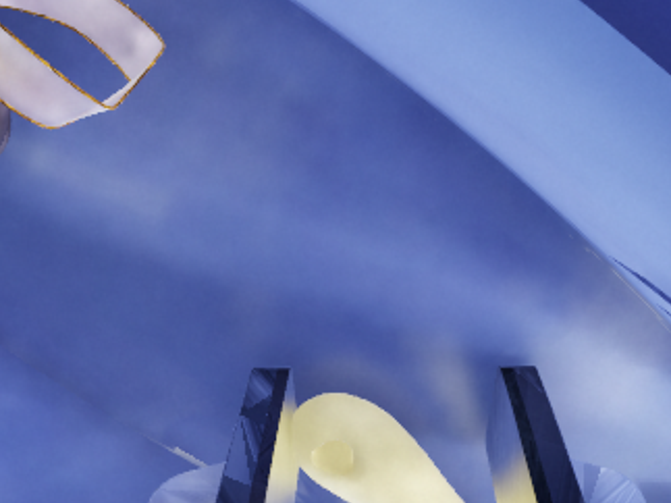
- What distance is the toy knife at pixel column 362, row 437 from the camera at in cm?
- 9.7 cm
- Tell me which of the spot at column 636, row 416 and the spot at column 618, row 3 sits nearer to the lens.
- the spot at column 618, row 3
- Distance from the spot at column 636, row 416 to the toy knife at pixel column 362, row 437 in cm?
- 6.3 cm
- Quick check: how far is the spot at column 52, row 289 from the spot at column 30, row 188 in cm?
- 2.1 cm
